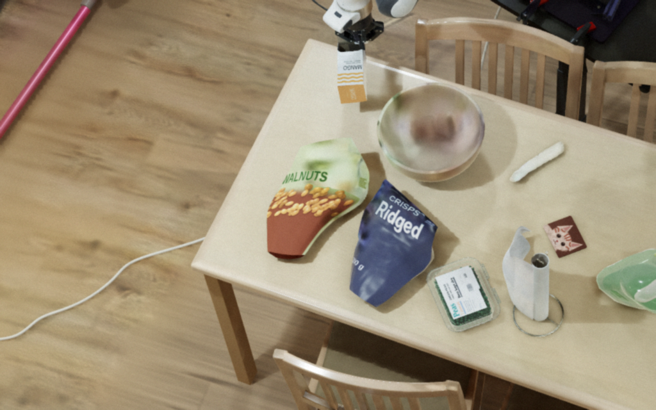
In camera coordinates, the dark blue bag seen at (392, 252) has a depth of 4.64 m.
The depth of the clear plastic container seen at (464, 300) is 4.57 m.
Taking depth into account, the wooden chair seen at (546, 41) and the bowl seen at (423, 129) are 0.40 m apart.
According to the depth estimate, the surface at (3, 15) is 6.16 m from the camera.
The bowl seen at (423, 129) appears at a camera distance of 4.87 m.
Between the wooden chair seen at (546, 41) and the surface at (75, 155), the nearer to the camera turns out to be the wooden chair seen at (546, 41).
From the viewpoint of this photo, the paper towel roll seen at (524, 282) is 4.44 m away.
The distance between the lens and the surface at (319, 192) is 4.71 m.
